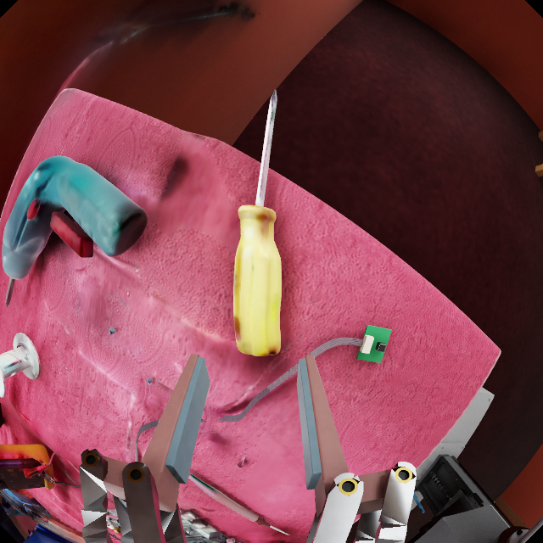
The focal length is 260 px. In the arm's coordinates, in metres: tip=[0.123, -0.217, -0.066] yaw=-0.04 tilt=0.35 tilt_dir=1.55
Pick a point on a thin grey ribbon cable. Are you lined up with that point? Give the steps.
Thin grey ribbon cable: pixel (261, 394)
Going straight down, the gripper lands at: (255, 355)
Error right in the picture ~ 0.003 m
Error up in the picture ~ -0.038 m
Picture right, in the arm's axes = (cos(yaw), sin(yaw)) = (cos(-0.04), sin(-0.04)) = (0.999, -0.040)
Picture up, in the arm's axes = (-sin(yaw), cos(yaw)) = (0.040, 0.999)
Move = error right * picture right + error up * picture up = 0.003 * (0.999, -0.040) + (-0.038) * (0.040, 0.999) = (0.001, -0.038) m
Target = tip + move = (0.123, -0.217) + (0.001, -0.038) = (0.124, -0.255) m
Length of the move = sqrt(0.001**2 + (-0.038)**2) = 0.038 m
Lined up (within 0.02 m)? 0.038 >= 0.02, so no
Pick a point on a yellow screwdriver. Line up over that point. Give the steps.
Yellow screwdriver: pixel (261, 277)
Going straight down, the gripper lands at: (255, 355)
Error right in the picture ~ 0.004 m
Error up in the picture ~ 0.046 m
Picture right, in the arm's axes = (cos(yaw), sin(yaw)) = (cos(-0.04), sin(-0.04)) = (0.999, -0.040)
Picture up, in the arm's axes = (-sin(yaw), cos(yaw)) = (0.040, 0.999)
Move = error right * picture right + error up * picture up = 0.004 * (0.999, -0.040) + 0.046 * (0.040, 0.999) = (0.006, 0.046) m
Target = tip + move = (0.123, -0.217) + (0.006, 0.046) = (0.129, -0.171) m
Length of the move = sqrt(0.006**2 + 0.046**2) = 0.046 m
Already lined up (within 0.02 m)? 0.046 >= 0.02, so no
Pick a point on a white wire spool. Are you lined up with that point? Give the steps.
White wire spool: pixel (22, 347)
Going straight down, the gripper lands at: (255, 355)
Error right in the picture ~ -0.251 m
Error up in the picture ~ -0.030 m (as if seen from straight overhead; perspective puts the point's pixel above the landing spot)
Picture right, in the arm's axes = (cos(yaw), sin(yaw)) = (cos(-0.04), sin(-0.04)) = (0.999, -0.040)
Picture up, in the arm's axes = (-sin(yaw), cos(yaw)) = (0.040, 0.999)
Move = error right * picture right + error up * picture up = -0.251 * (0.999, -0.040) + (-0.030) * (0.040, 0.999) = (-0.252, -0.020) m
Target = tip + move = (0.123, -0.217) + (-0.252, -0.020) = (-0.129, -0.237) m
Length of the move = sqrt((-0.252)**2 + (-0.020)**2) = 0.253 m
Lined up (within 0.02 m)? 0.253 >= 0.02, so no
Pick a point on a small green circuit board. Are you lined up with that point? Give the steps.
Small green circuit board: pixel (373, 341)
Going straight down, the gripper lands at: (255, 355)
Error right in the picture ~ 0.081 m
Error up in the picture ~ -0.002 m
Picture right, in the arm's axes = (cos(yaw), sin(yaw)) = (cos(-0.04), sin(-0.04)) = (0.999, -0.040)
Picture up, in the arm's axes = (-sin(yaw), cos(yaw)) = (0.040, 0.999)
Move = error right * picture right + error up * picture up = 0.081 * (0.999, -0.040) + (-0.002) * (0.040, 0.999) = (0.081, -0.005) m
Target = tip + move = (0.123, -0.217) + (0.081, -0.005) = (0.204, -0.222) m
Length of the move = sqrt(0.081**2 + (-0.005)**2) = 0.081 m
Lined up (within 0.02 m)? 0.081 >= 0.02, so no
